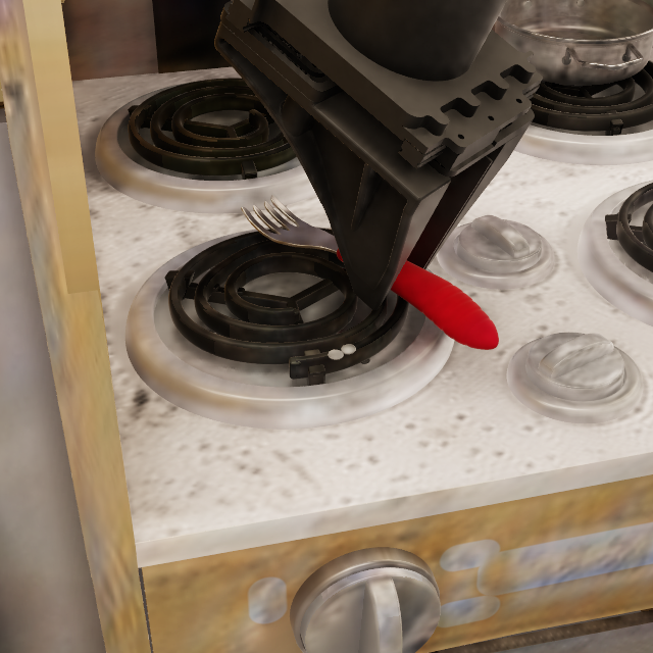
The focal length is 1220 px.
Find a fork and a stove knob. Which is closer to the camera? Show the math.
Fork: pixel (466, 323), depth ≈ 47.5 cm
Stove knob: pixel (516, 247), depth ≈ 53.7 cm
Compare the depths: 47.5 < 53.7
Closer: fork
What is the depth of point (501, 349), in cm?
50.1
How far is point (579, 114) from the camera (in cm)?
64.0
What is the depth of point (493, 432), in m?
0.458
